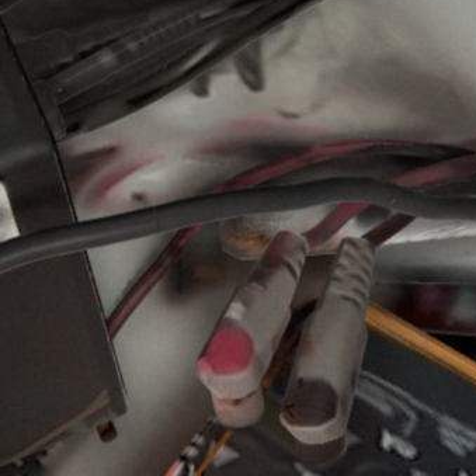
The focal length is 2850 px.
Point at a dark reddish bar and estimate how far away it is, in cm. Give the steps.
Position in the image: (471, 313)
Edge pixels: (452, 333), (453, 282)
Span in pixels = sqrt((453 - 452)**2 + (333 - 282)**2) = 51 px
Physical span ~ 1.1 cm
Depth = focal length * physical span / span in pixels = 2850 * 1.1 / 51 = 61.5 cm
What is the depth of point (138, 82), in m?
0.652
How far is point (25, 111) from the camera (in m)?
0.506
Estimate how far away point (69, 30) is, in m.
0.666
